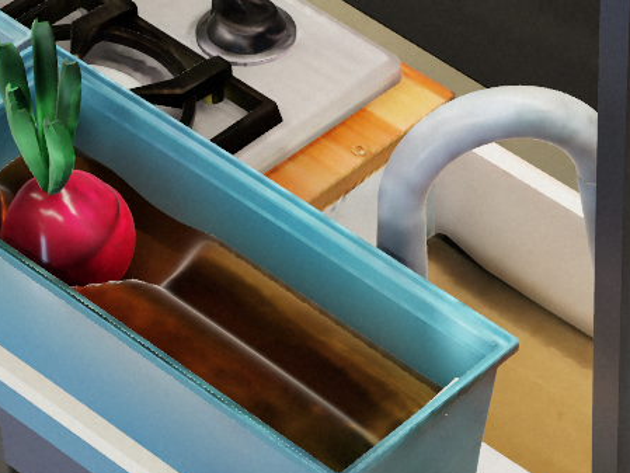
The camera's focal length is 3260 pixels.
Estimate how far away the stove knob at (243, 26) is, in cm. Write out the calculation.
Physical size ~ 3.8 cm
Endpoints: (206, 26), (285, 26)
Size in the image = 285 - 206 = 79 px
Depth = focal length * physical size / size in the image = 3260 * 3.8 / 79 = 156.8 cm
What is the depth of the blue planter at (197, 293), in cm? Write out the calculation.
Physical size ~ 11.4 cm
Endpoints: (113, 425), (271, 179)
Size in the image = sqrt((271 - 113)**2 + (425 - 179)**2) = 292 px
Depth = focal length * physical size / size in the image = 3260 * 11.4 / 292 = 127.3 cm
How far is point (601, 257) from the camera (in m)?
1.052
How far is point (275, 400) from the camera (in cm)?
122.2
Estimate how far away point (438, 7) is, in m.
2.492
